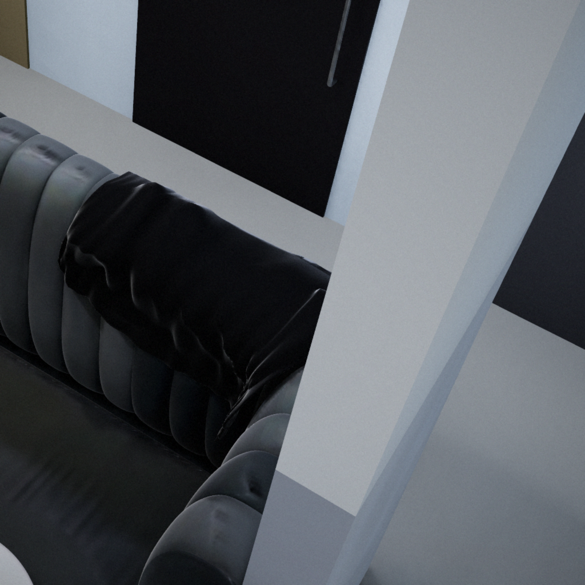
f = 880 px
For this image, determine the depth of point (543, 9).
The depth is 0.58 metres.
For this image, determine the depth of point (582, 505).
The depth is 2.66 metres.
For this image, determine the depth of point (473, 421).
The depth is 2.82 metres.
